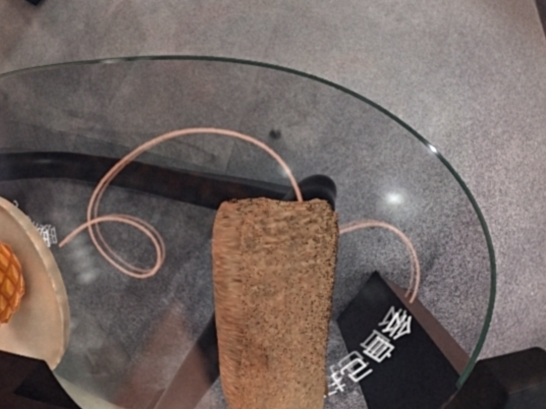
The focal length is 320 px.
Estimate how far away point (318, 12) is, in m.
0.52
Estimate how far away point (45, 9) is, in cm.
49.4
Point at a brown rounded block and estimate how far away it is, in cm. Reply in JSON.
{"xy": [261, 244], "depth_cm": 18.5}
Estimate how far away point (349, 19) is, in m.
0.52
